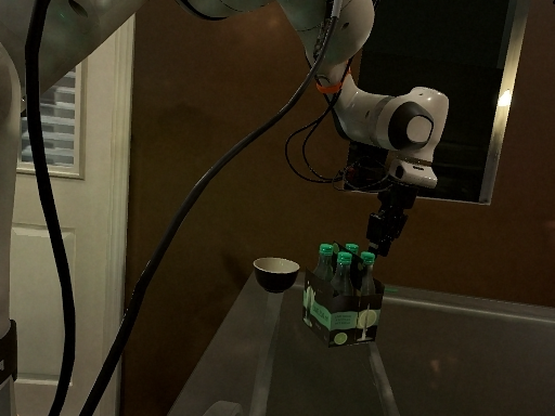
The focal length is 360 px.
closer to viewer point (43, 49) vs point (339, 276): Point (43, 49)
greater camera distance (the green capped bottle @ (338, 281), point (14, 410)): The green capped bottle @ (338, 281)
point (324, 262) camera range: 688 millimetres
